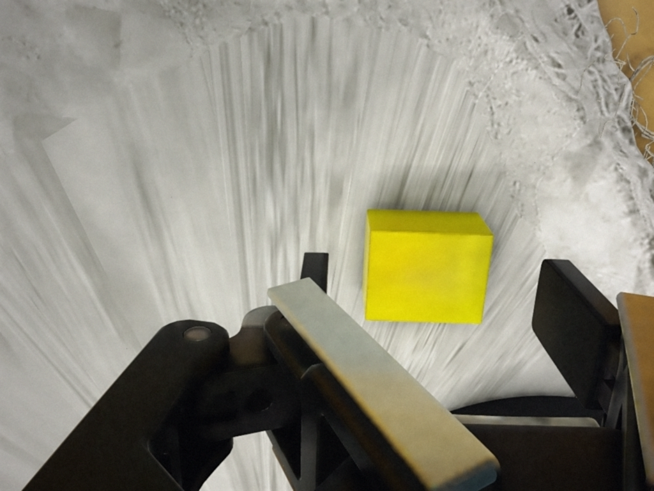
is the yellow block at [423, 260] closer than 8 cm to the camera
nope

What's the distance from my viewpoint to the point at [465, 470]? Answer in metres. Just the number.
0.072

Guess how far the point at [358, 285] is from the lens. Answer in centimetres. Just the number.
20.3

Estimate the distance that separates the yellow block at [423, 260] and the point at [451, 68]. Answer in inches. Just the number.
2.2

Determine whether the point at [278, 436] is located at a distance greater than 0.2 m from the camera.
nope

